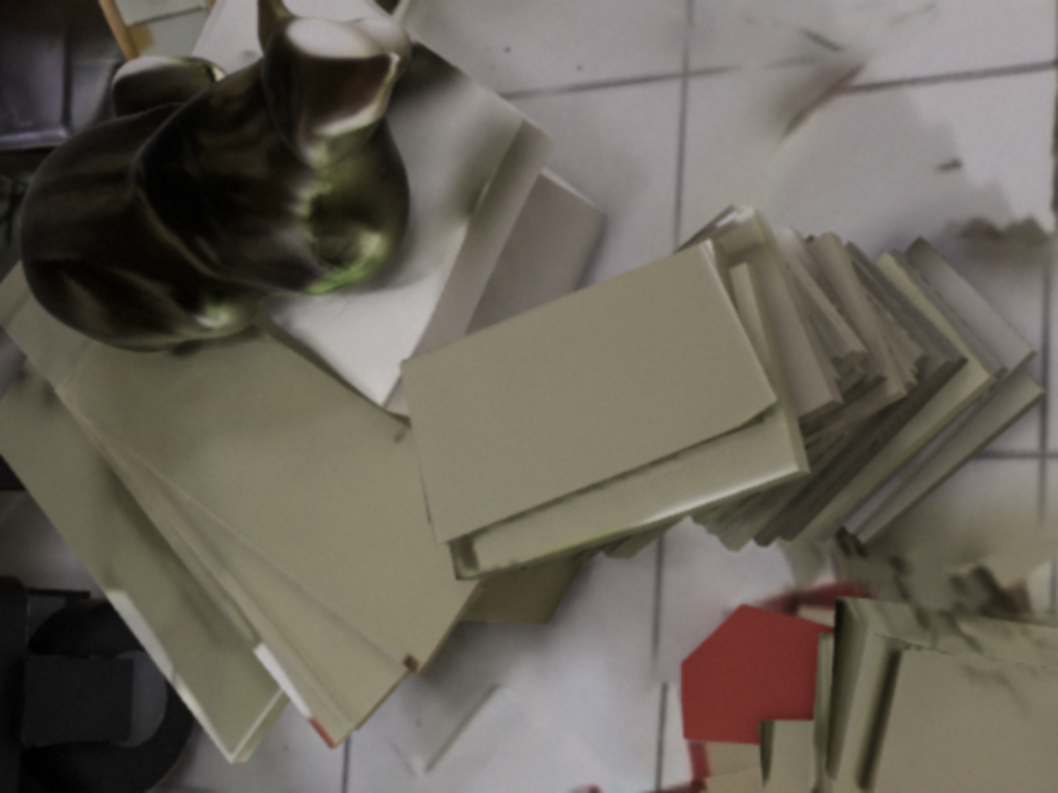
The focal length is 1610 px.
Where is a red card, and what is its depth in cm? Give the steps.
Pixel: (752, 647)
Opposite edges: (735, 743), (766, 609)
Size in pixels = √((766 − 735)² + (743 − 609)²) = 138 px
Real size ≈ 10.2 cm
Distance from the camera = focal length × real size / size in pixels = 1610 × 10.2 / 138 = 119.0 cm
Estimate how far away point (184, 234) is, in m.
1.028
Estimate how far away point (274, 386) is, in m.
1.158
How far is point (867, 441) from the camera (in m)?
1.087
